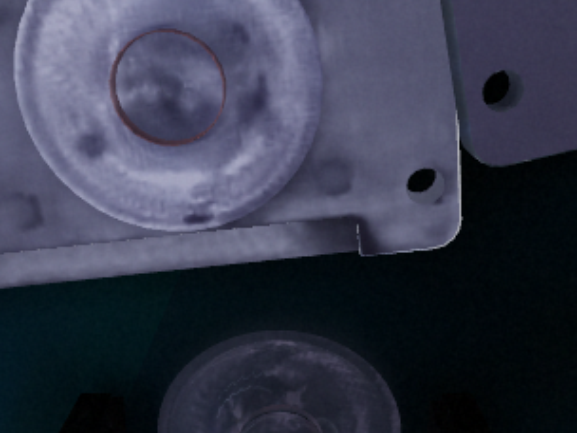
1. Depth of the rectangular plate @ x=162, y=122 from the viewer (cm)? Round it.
12 cm, roughly.
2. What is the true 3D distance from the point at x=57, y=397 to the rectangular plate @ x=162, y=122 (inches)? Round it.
~3 in
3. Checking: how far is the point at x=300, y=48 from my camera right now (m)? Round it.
0.11 m from the camera.
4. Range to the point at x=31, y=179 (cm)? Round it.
I'd estimate 12 cm.
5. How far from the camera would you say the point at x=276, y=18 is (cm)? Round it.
About 11 cm.
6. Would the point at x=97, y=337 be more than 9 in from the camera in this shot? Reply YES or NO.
NO
